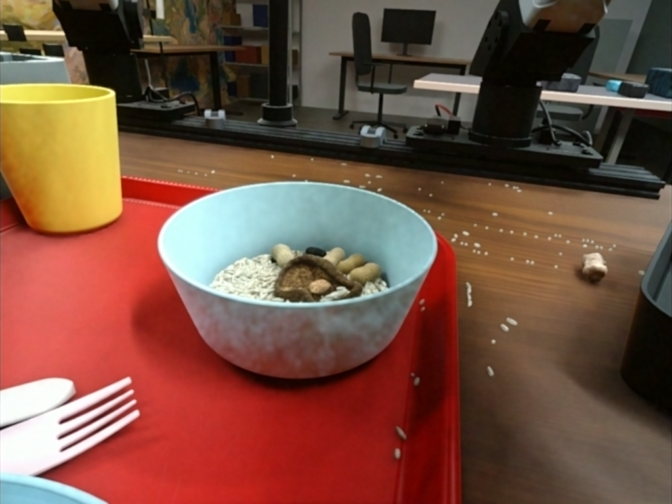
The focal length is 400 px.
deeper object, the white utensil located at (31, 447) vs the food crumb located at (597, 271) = The food crumb.
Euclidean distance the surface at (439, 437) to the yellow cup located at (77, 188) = 0.246 metres.
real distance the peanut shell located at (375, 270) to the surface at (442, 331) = 0.050 metres.
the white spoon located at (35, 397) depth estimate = 0.141 metres.
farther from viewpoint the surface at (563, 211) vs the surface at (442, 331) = The surface at (563, 211).
